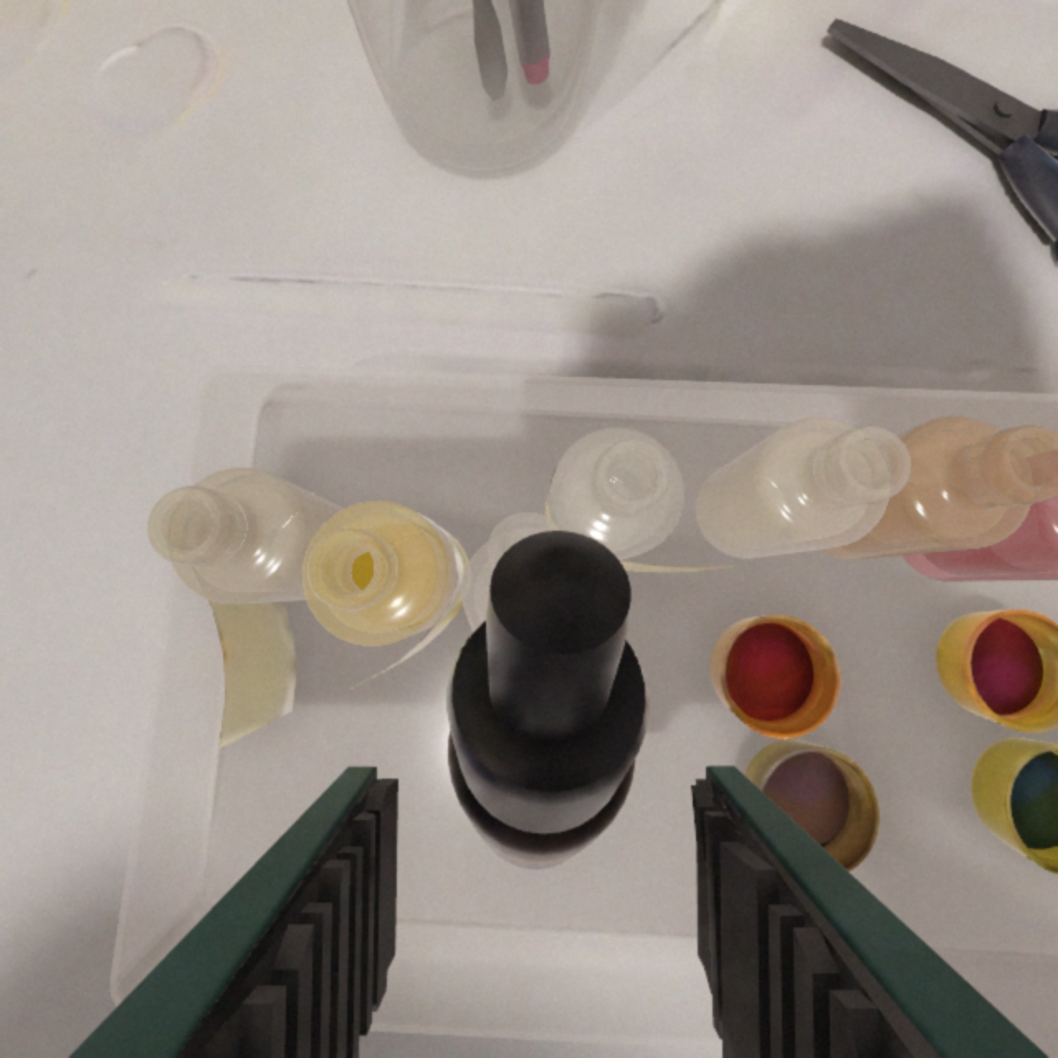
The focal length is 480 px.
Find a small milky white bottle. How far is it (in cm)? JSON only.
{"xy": [797, 508], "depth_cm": 8.6}
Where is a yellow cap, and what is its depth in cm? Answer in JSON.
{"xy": [1010, 667], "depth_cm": 11.5}
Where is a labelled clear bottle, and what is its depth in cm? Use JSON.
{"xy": [212, 539], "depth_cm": 7.3}
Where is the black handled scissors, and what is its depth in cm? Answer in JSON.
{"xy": [1010, 124], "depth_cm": 13.4}
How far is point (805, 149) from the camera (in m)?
0.139
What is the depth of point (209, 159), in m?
0.138
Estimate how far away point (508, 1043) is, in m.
0.110
